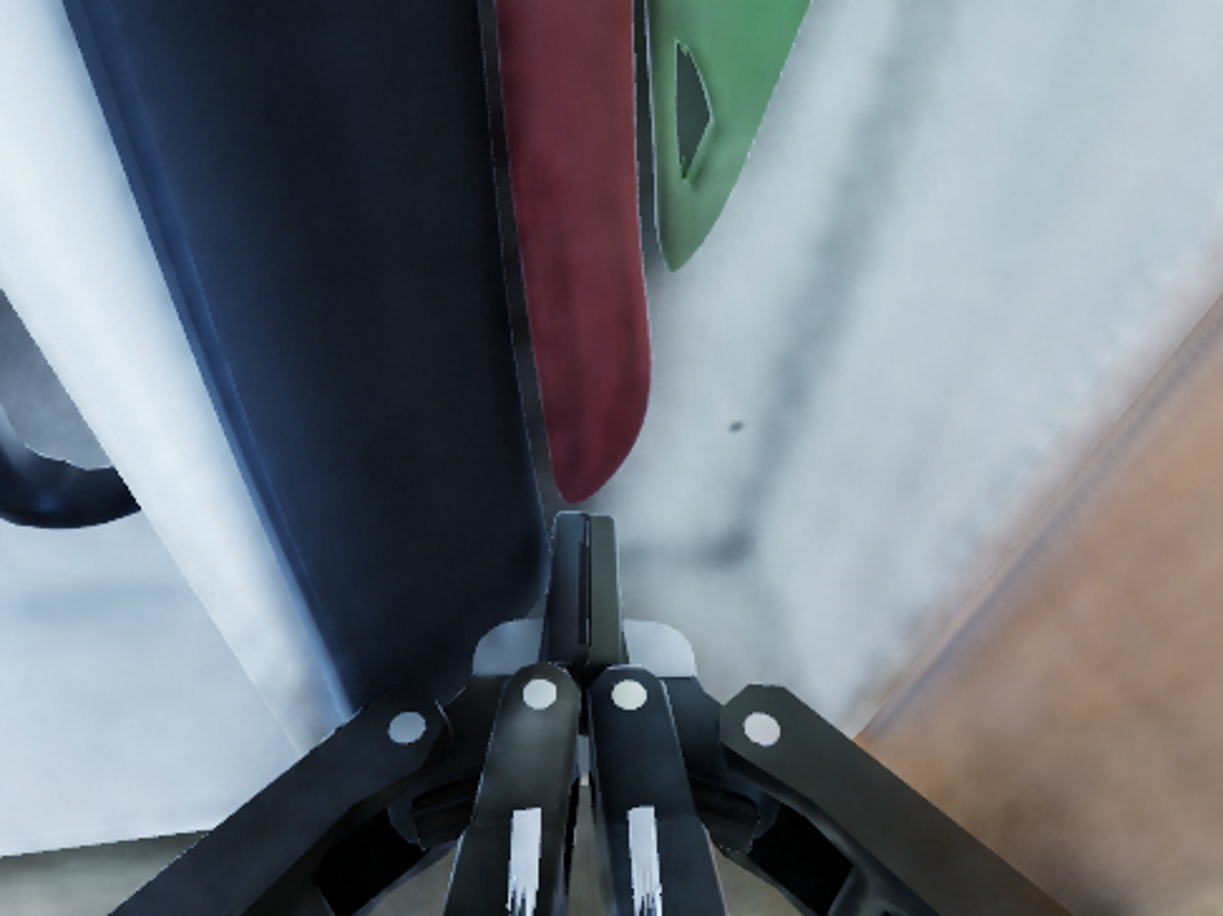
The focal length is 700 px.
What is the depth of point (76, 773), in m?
0.125
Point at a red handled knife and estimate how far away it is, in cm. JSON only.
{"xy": [562, 252], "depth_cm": 9.0}
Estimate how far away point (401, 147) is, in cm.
7.2
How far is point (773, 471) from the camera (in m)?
0.139
